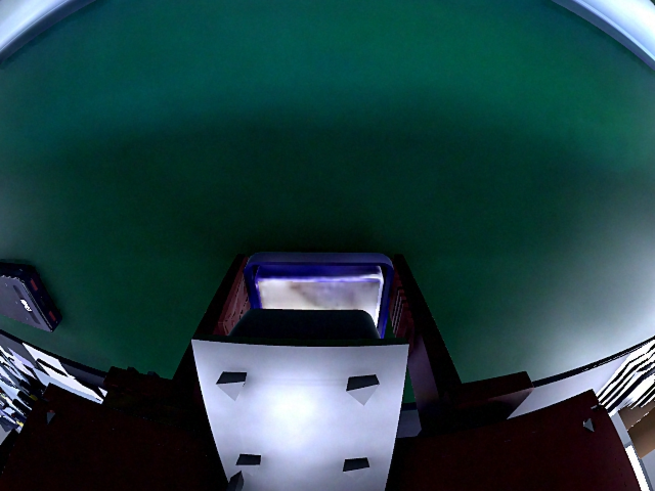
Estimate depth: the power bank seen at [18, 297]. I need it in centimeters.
Looks like 14.7 centimeters.
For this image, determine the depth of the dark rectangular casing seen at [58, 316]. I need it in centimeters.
Its depth is about 17.8 centimeters.
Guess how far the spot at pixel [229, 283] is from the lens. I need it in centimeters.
I'd estimate 11.1 centimeters.
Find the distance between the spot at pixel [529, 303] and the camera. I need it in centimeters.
16.7 centimeters.
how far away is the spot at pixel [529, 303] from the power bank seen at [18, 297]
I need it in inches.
About 16.7 inches apart.
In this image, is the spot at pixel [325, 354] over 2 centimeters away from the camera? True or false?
true
